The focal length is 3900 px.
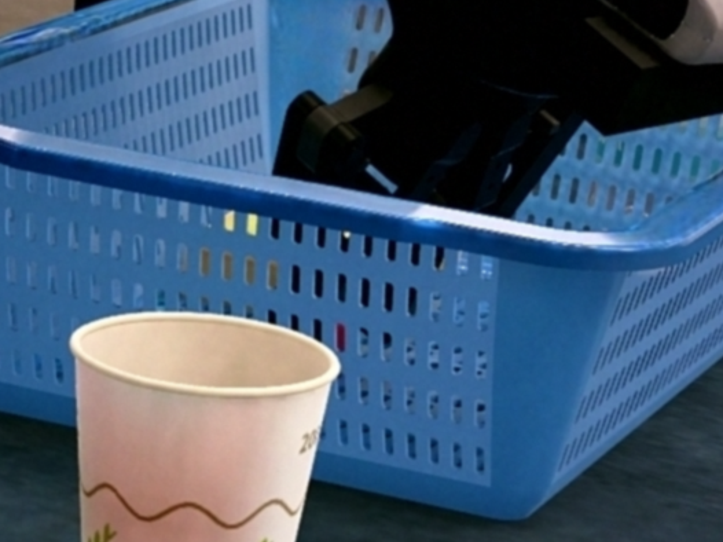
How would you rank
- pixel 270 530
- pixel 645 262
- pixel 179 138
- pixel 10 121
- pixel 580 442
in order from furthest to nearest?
pixel 179 138, pixel 10 121, pixel 580 442, pixel 645 262, pixel 270 530

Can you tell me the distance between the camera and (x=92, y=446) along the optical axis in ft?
3.348

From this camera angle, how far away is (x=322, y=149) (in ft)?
3.917

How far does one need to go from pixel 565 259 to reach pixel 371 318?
74mm

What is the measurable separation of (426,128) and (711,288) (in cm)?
11.7

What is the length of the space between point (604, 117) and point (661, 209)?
3.2 cm

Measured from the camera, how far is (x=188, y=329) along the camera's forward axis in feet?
3.489

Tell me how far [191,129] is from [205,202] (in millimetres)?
263

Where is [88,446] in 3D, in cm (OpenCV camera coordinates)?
(-7.1, 4.6, 102.3)

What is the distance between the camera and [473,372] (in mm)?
1145

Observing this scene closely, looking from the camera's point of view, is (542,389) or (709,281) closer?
(542,389)

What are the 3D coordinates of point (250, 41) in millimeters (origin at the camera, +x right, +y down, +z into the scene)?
(-41, -84, 1440)

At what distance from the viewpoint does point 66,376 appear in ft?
3.947

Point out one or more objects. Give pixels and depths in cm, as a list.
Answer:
- blue plastic basket [610, 354]: 117.1 cm
- white paper cup [154, 460]: 100.8 cm

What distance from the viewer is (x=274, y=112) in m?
1.458

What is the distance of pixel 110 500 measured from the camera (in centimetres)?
101.9

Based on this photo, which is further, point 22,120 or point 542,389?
point 22,120

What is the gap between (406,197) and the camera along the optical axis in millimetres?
1228
